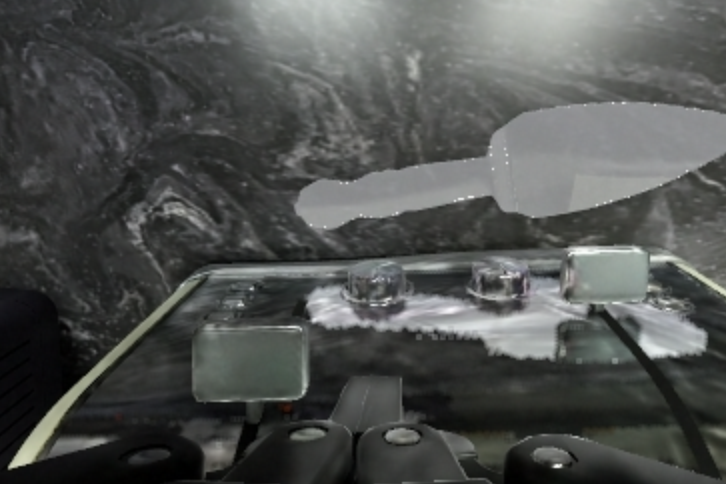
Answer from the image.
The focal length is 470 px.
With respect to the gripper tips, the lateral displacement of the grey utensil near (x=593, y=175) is one hundred nine millimetres to the right.
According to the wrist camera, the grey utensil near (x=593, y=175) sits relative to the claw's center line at eighty-one millimetres up.
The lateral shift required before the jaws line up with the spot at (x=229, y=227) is ninety-two millimetres to the left.
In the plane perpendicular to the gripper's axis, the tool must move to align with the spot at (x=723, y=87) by one hundred seventy-seven millimetres to the right and one hundred twenty-seven millimetres up.
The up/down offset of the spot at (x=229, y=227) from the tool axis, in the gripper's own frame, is fifty-three millimetres up.
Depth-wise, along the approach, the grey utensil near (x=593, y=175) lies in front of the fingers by one hundred forty-two millimetres.
